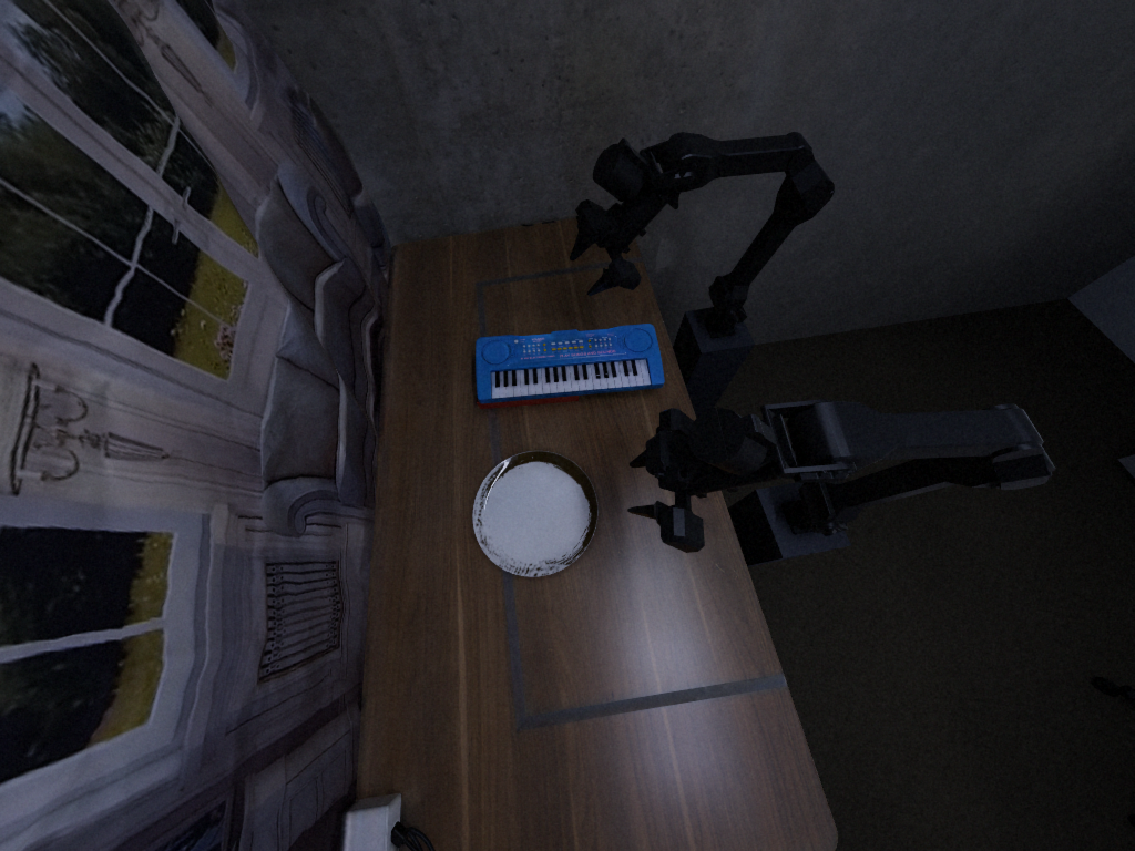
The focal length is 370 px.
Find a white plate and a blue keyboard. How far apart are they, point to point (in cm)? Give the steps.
White plate: at (531, 532), depth ≈ 77.0 cm
Blue keyboard: at (535, 376), depth ≈ 84.6 cm
Gap in the image plane ≈ 33.3 cm
Depth gap = 84.6 - 77.0 = 7.6 cm
Total distance = √(gap in the image plane² + depth gap²) = √(33.3² + 7.6²) = 34.2 cm
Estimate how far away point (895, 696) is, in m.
1.323
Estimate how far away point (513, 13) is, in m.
0.766
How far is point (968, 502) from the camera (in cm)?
159.6
